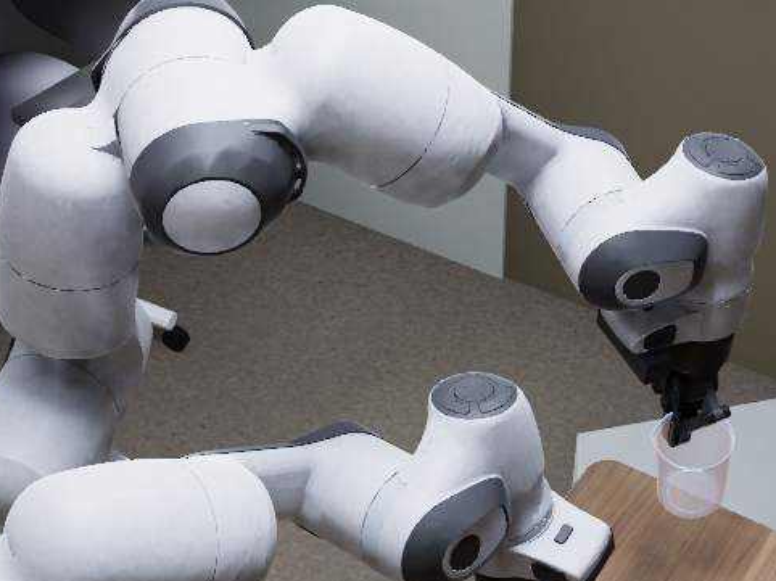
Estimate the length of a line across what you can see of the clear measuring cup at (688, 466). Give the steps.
Actual size ≈ 6.8 cm
Opposite edges: (657, 462), (727, 471)
Size in pixels = √((727 - 657)² + (471 - 462)²) = 71 px
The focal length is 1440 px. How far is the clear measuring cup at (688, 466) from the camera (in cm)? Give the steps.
Distance = focal length × actual size / size in pixels = 1440 × 6.8 / 71 = 137.9 cm
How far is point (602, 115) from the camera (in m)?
2.756
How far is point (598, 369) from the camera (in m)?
2.991
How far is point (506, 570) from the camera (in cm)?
121.5
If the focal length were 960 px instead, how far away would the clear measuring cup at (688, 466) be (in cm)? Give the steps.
Distance = focal length × actual size / size in pixels = 960 × 6.8 / 71 = 91.9 cm
